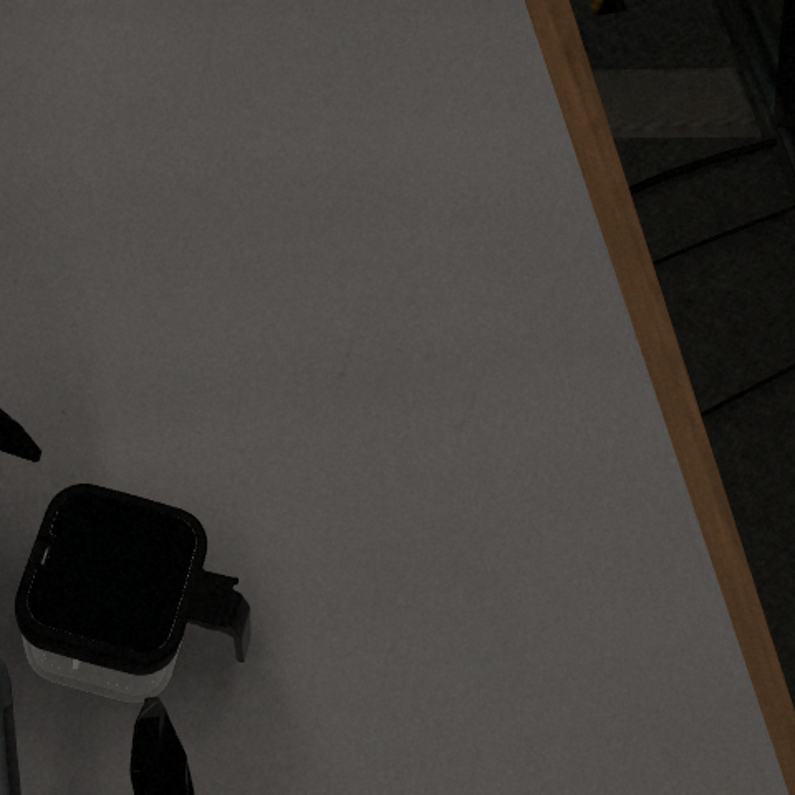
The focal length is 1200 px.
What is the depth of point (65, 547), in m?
0.53
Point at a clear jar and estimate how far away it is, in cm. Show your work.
Pixel: (95, 590)
Endpoints: (25, 568), (251, 633)
Size in pixels = sqrt((251 - 25)^2 + (633 - 568)^2) = 235 px
Real size ≈ 10.7 cm
Distance from the camera = focal length * real size / size in pixels = 1200 * 10.7 / 235 = 54.6 cm
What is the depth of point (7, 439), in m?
0.53
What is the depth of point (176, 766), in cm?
37.0
